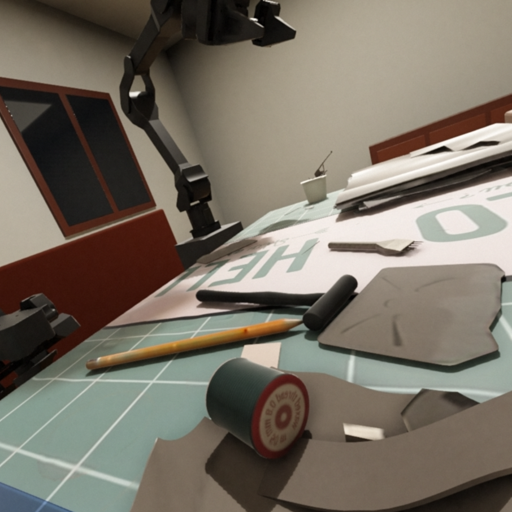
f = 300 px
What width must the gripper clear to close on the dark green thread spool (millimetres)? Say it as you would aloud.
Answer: Twenty-five millimetres.
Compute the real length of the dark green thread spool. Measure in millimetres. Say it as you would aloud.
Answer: Thirty-six millimetres.
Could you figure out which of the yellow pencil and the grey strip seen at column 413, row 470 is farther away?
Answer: The yellow pencil.
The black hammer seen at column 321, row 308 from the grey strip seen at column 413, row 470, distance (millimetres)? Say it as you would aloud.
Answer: One hundred one millimetres.
